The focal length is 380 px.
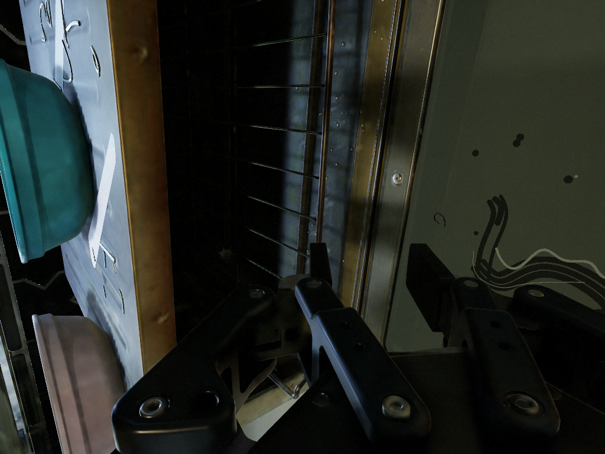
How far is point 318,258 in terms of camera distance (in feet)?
0.494

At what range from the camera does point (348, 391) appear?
0.080m

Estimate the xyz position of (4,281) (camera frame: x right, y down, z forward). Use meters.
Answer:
(-0.424, 0.078, 0.536)

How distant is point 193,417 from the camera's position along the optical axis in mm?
73

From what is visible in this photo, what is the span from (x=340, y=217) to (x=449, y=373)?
24.6 centimetres

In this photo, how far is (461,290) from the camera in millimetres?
121

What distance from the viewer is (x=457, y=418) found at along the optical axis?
77mm

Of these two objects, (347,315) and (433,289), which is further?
(433,289)

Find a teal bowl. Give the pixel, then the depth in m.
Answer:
[57, 214], 0.201 m

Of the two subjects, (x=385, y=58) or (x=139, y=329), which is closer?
(x=139, y=329)

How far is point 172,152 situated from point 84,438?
326 mm

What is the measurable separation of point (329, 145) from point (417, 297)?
0.648ft

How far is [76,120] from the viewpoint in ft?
0.696

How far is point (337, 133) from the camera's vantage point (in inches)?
12.47

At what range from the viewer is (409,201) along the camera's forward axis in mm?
279

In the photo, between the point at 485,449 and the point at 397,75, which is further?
the point at 397,75

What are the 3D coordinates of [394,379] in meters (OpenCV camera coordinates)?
(0.019, 0.032, 0.078)

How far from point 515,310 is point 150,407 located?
0.358ft
